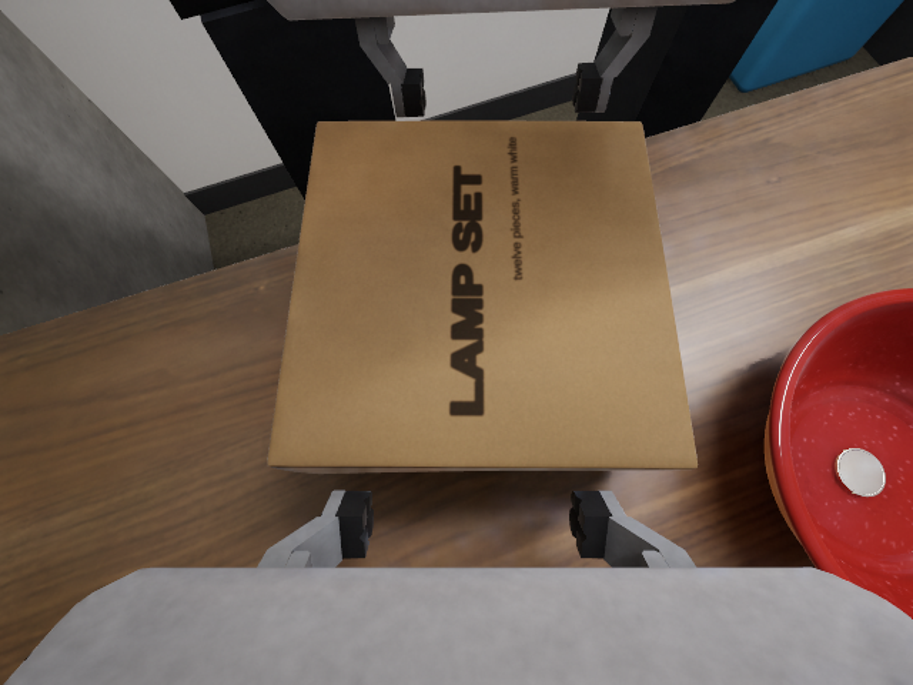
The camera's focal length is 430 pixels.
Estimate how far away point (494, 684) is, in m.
0.09
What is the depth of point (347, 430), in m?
0.15
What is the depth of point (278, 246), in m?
1.27
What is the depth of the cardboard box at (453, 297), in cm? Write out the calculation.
Actual span ≈ 14.9 cm
Edge pixels: (291, 297), (671, 297)
Apparent span = 671 - 291 = 380 px
Depth = focal length × actual span / apparent span = 430 × 14.9 / 380 = 16.9 cm
